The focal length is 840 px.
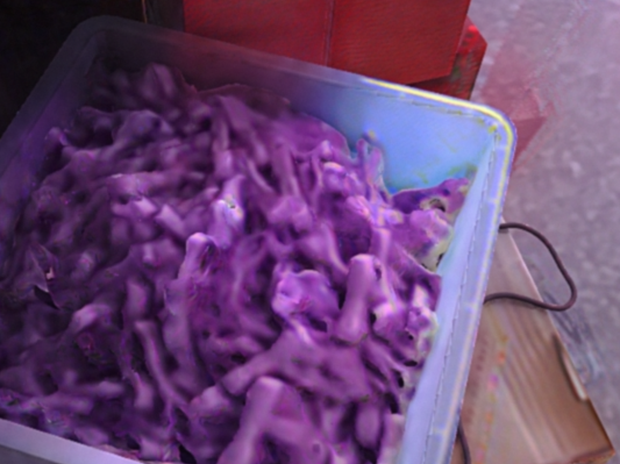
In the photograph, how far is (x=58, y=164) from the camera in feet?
1.739

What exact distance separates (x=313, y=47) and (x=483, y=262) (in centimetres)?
21.8

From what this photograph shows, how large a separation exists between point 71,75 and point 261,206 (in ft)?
0.516

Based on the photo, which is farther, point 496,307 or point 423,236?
point 496,307

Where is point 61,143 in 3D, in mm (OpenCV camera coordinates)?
(-158, -56, 531)

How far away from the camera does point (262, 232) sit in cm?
49.1

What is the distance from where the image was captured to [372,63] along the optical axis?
0.636 metres

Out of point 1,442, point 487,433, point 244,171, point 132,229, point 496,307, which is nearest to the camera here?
point 1,442

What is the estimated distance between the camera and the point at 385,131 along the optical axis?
55.8 centimetres

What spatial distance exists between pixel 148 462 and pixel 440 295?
20.8 cm

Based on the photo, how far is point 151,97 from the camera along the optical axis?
564mm

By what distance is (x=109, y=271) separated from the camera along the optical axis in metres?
0.453

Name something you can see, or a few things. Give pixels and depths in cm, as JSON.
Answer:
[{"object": "dark cord", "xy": [510, 294], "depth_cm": 61.9}]

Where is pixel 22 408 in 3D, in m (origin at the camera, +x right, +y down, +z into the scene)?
(-0.151, 0.093, 0.434)

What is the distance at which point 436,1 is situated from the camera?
60.9 centimetres

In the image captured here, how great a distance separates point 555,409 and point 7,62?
22.09 inches

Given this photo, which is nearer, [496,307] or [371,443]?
[371,443]

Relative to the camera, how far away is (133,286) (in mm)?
456
